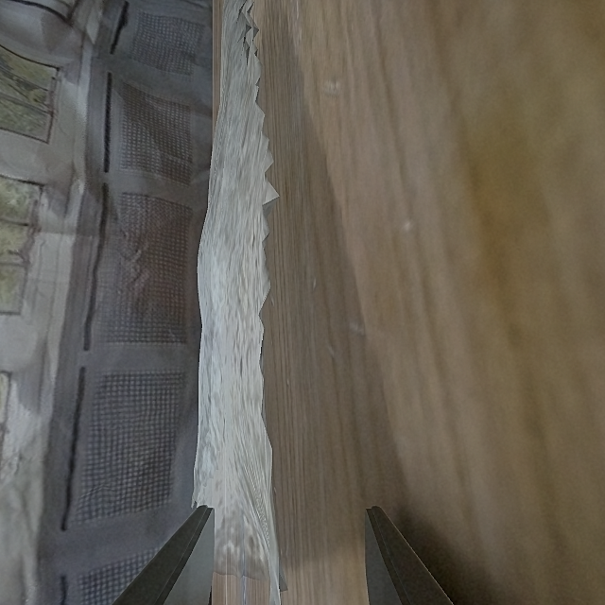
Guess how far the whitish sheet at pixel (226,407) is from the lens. 14.8 cm
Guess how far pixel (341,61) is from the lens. 9.1 cm
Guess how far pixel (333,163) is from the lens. 9.5 cm
